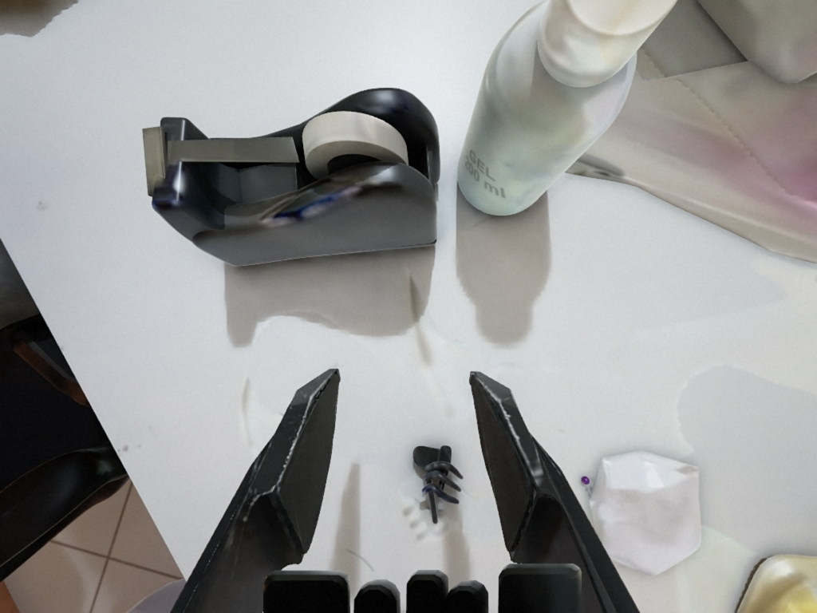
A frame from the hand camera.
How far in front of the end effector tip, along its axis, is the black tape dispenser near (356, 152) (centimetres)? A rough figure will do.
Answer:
Still 4 cm.
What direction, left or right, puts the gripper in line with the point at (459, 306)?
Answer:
Should be right.
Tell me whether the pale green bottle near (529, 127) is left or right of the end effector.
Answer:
Right, that's it.
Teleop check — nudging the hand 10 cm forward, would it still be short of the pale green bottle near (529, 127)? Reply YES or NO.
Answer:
NO
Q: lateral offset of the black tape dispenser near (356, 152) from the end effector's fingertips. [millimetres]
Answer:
19 mm to the left, more or less.
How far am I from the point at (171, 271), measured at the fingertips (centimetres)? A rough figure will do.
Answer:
Looks like 18 cm.
